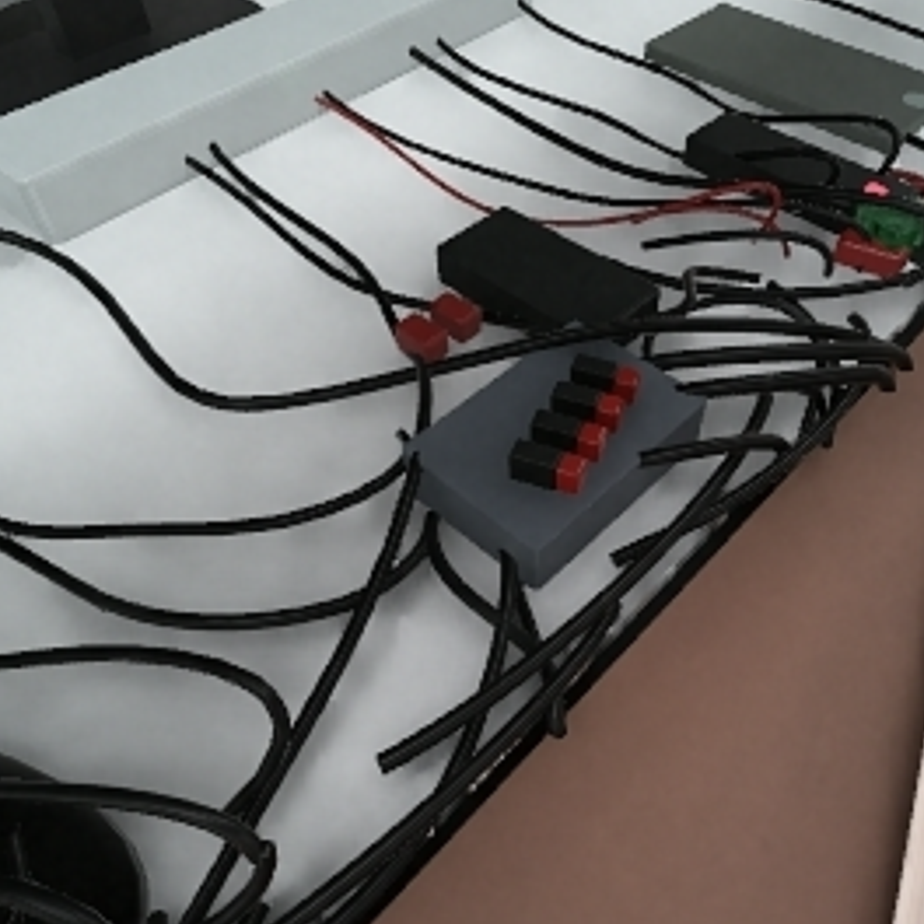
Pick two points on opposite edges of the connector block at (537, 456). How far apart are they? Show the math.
Real span ≈ 9.1 cm
Endpoints: (457, 531), (641, 360)
Span in pixels = √((641 − 457)² + (531 − 360)²) = 251 px
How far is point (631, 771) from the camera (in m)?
0.23
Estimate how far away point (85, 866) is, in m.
0.21
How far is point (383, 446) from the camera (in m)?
0.32
